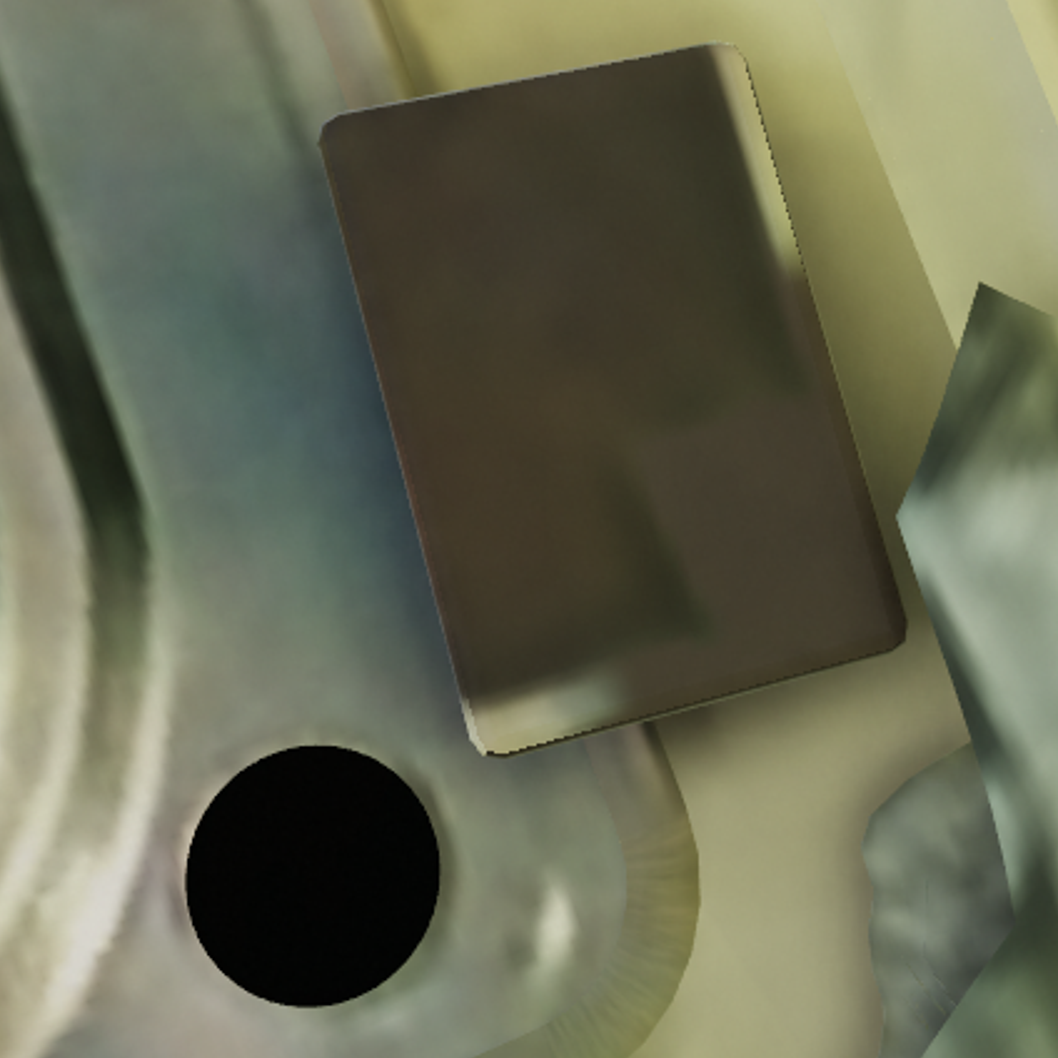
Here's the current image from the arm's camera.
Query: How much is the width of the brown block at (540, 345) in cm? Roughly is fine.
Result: approximately 7 cm
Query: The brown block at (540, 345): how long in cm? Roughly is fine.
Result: approximately 10 cm
